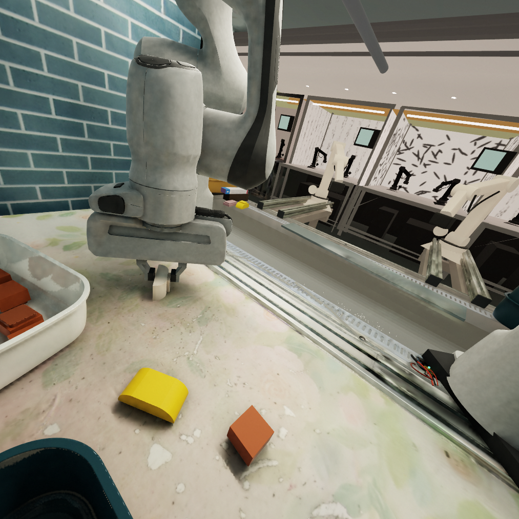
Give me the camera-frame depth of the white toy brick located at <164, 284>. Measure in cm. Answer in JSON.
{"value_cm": 36.2}

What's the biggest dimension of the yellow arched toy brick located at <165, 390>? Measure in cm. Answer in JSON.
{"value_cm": 6.0}

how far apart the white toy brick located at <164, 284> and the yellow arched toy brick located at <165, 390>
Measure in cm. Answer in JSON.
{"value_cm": 17.3}

